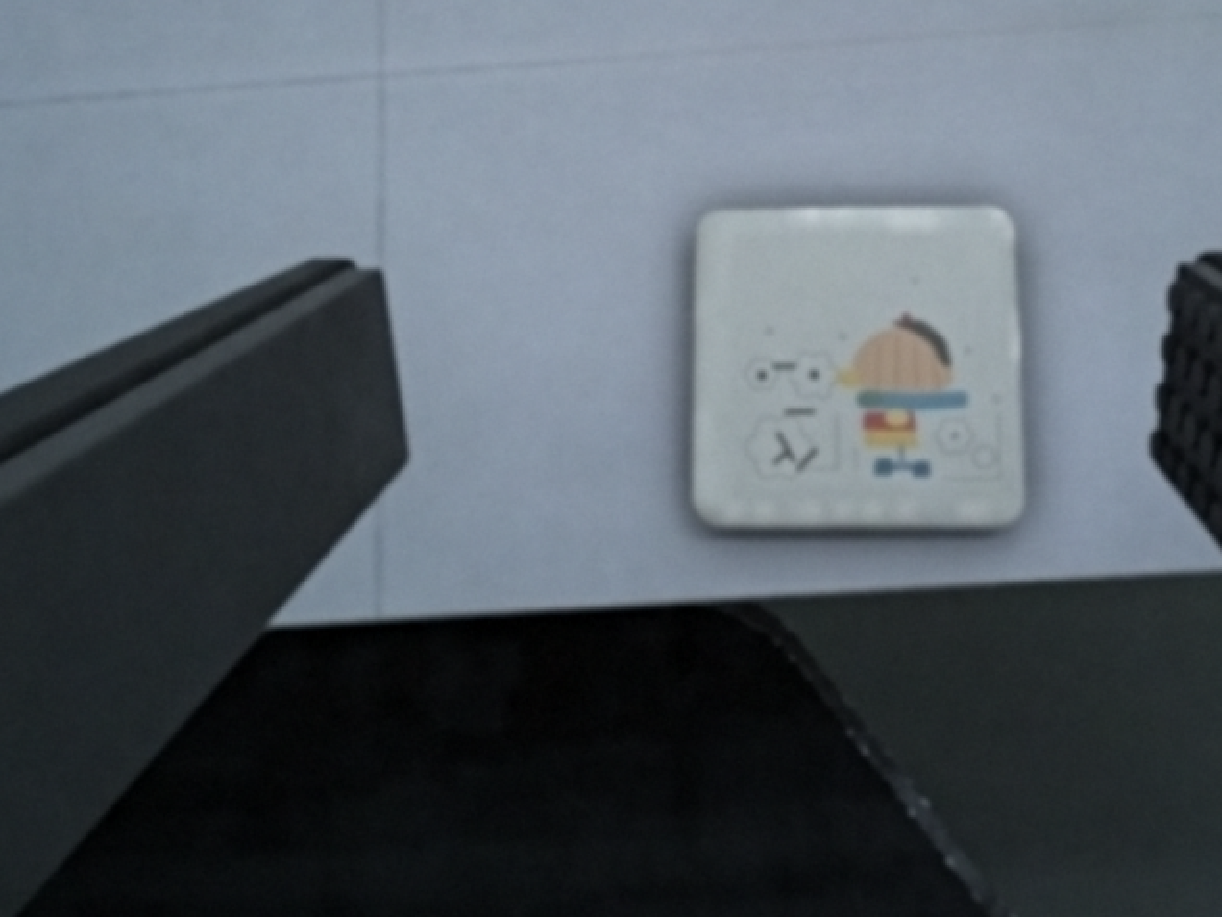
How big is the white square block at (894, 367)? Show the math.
True span ≈ 5.7 cm
Edges: (692, 367), (1019, 367)
Span in the image = 1019 − 692 = 327 px
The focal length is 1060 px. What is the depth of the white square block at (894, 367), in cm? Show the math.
Distance = focal length × true span ÷ span in the image = 1060 × 5.7 ÷ 327 = 18.5 cm
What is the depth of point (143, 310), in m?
0.195
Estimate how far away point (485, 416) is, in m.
0.190
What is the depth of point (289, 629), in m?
0.382
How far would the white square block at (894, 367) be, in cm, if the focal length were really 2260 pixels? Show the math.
Distance = focal length × true span ÷ span in the image = 2260 × 5.7 ÷ 327 = 39.4 cm
